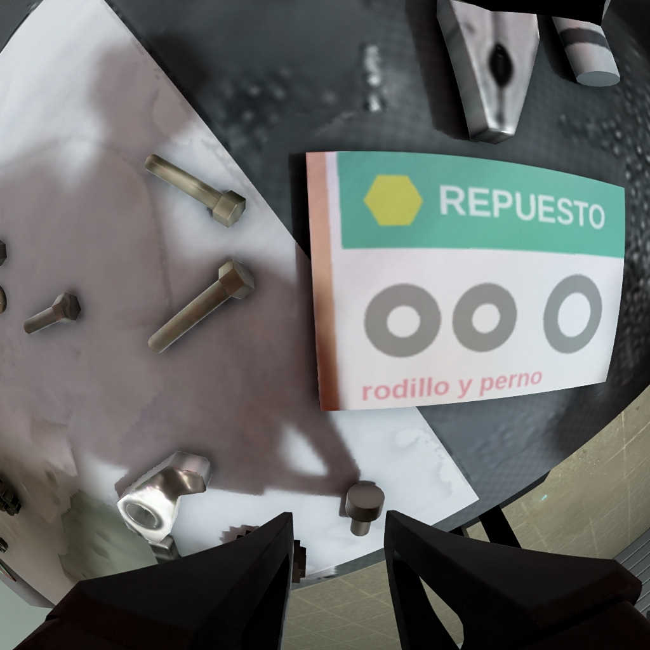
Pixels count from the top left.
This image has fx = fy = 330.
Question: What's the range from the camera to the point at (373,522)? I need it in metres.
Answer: 0.115 m.

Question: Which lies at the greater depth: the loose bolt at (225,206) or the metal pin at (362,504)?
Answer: The metal pin.

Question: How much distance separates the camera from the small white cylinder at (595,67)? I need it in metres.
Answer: 0.055 m.

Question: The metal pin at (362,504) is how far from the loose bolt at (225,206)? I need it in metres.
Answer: 0.097 m.

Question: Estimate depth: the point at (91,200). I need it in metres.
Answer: 0.080 m.

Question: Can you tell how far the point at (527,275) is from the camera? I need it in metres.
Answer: 0.079 m.

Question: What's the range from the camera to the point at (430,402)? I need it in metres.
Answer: 0.090 m.

